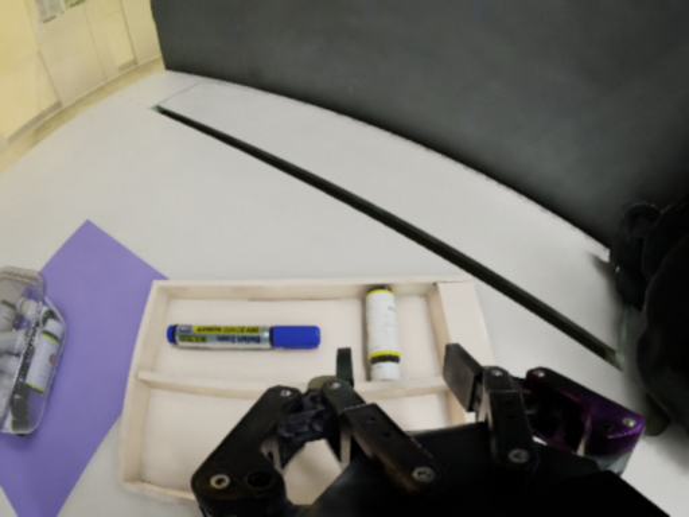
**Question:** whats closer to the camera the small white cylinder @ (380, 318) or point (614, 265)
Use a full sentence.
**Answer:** In the comparison between the small white cylinder @ (380, 318) and point (614, 265), the closer to the camera is the small white cylinder @ (380, 318).

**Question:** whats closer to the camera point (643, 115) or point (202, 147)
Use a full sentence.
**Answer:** In the comparison between point (643, 115) and point (202, 147), the closer to the camera is point (643, 115).

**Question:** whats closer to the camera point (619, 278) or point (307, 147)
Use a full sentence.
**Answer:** In the comparison between point (619, 278) and point (307, 147), the closer to the camera is point (619, 278).

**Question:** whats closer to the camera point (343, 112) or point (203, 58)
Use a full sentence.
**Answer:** In the comparison between point (343, 112) and point (203, 58), the closer to the camera is point (343, 112).

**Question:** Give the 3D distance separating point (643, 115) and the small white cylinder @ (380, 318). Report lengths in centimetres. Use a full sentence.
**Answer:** In the real scene, point (643, 115) and the small white cylinder @ (380, 318) are separated by 36.0 cm, point to point.

